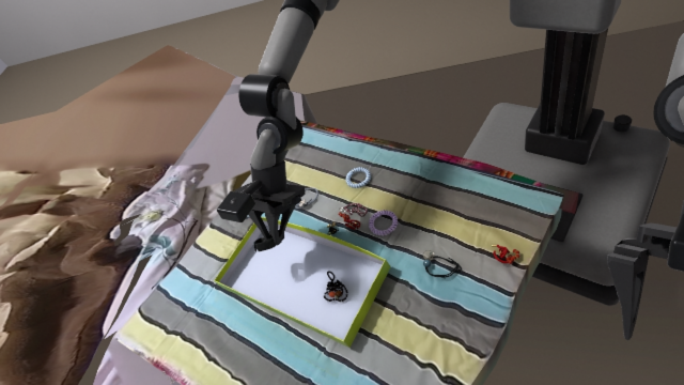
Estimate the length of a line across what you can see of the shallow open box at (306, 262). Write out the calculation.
Physical span ≈ 16.6 cm
Edge pixels: (282, 316), (321, 233)
Apparent span = sqrt((321 - 282)^2 + (316 - 233)^2) = 92 px
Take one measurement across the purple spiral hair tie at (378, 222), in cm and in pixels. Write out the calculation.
Physical span ≈ 5.3 cm
Edge pixels: (368, 222), (397, 222)
Apparent span = 397 - 368 = 29 px
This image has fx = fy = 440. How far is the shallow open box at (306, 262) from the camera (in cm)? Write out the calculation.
Distance = focal length * physical span / apparent span = 440 * 16.6 / 92 = 79.4 cm
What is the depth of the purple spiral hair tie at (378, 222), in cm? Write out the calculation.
Distance = focal length * physical span / apparent span = 440 * 5.3 / 29 = 80.4 cm
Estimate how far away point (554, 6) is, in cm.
74.5
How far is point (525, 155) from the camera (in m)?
1.21
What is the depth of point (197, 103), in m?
1.34
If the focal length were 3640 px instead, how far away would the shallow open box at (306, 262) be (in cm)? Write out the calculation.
Distance = focal length * physical span / apparent span = 3640 * 16.6 / 92 = 656.8 cm
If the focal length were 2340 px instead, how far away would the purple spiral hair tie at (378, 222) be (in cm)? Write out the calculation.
Distance = focal length * physical span / apparent span = 2340 * 5.3 / 29 = 427.7 cm
